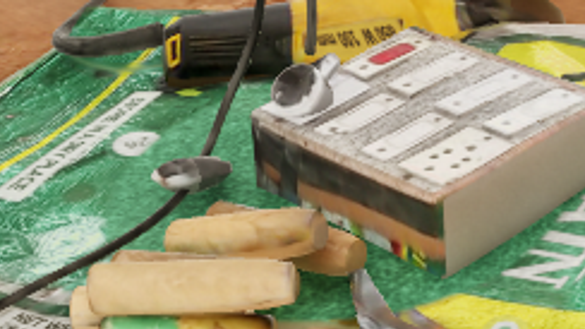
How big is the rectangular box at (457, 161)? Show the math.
Actual size ≈ 20.1 cm
Edge pixels: (271, 94), (565, 201)
Size in pixels = sqrt((565 - 271)^2 + (201 - 94)^2) = 313 px
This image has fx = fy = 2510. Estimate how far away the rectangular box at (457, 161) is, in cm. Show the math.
Distance from the camera = focal length * actual size / size in pixels = 2510 * 20.1 / 313 = 161.2 cm
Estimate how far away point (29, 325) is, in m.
1.547
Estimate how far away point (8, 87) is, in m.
1.852
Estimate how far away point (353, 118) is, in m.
1.591
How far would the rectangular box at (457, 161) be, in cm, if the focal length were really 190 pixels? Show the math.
Distance from the camera = focal length * actual size / size in pixels = 190 * 20.1 / 313 = 12.2 cm
